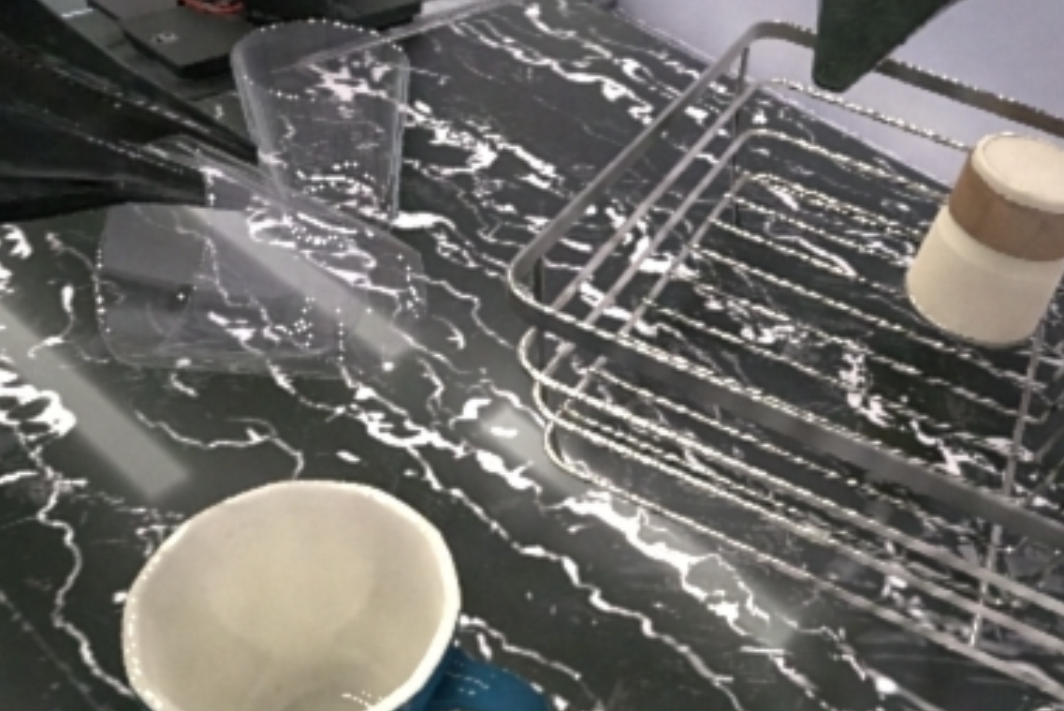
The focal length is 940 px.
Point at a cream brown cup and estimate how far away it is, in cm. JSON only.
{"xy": [1040, 198], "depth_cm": 44.5}
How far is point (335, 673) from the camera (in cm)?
33.4
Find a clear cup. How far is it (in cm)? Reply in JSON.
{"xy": [211, 265], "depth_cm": 23.0}
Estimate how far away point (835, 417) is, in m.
0.49
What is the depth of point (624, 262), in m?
0.55
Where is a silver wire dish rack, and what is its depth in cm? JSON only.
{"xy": [896, 467], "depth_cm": 30.9}
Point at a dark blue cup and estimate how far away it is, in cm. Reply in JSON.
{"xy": [332, 630], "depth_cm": 32.6}
